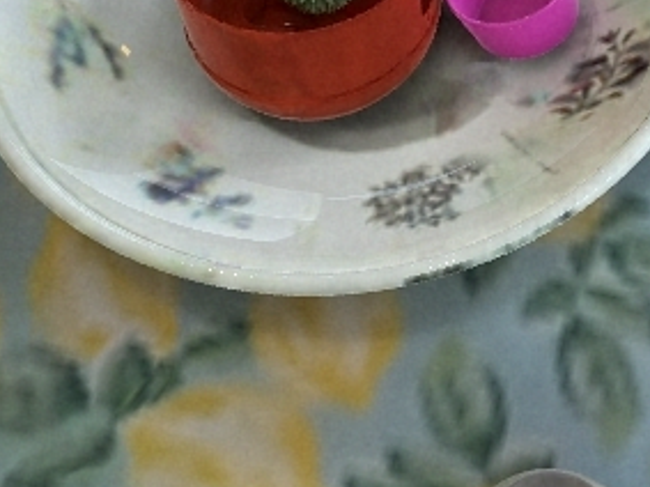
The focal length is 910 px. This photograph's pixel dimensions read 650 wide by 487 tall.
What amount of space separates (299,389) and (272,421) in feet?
0.055

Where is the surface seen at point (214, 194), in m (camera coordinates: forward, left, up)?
(0.403, 0.046, 0.022)

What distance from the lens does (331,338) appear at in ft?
1.287

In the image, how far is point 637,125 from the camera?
1.103ft

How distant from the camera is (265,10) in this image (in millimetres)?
459

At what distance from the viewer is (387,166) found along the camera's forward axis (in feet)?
1.339

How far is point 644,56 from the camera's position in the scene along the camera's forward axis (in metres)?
0.370

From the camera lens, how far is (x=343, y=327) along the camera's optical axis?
1.290 feet

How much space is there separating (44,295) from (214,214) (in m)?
0.094

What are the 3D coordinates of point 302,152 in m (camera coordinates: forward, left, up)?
(0.422, 0.009, 0.042)

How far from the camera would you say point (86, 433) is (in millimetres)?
397

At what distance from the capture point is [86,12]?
454 mm

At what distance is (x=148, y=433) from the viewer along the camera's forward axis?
1.285ft

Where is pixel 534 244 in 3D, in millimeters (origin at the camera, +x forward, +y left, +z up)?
(391, -92, -1)

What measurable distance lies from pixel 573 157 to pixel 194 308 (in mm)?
177
